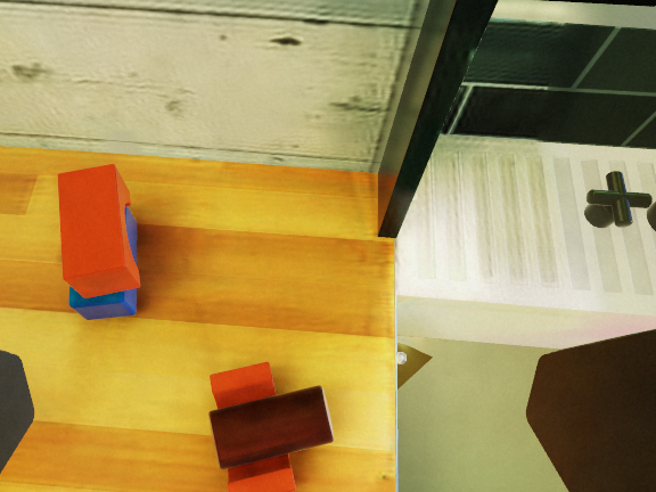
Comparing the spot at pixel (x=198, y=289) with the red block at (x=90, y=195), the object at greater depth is the spot at pixel (x=198, y=289).
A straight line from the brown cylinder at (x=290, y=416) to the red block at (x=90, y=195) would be 5.8 inches long.
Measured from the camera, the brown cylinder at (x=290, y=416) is 9.3 inches away.
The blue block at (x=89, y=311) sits 10.6 inches from the camera.
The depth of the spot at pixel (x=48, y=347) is 10.9 inches.
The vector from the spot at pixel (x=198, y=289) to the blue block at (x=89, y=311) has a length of 2.4 inches.
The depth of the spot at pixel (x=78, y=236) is 9.5 inches.
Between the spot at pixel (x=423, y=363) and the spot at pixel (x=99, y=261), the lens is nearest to the spot at pixel (x=99, y=261).
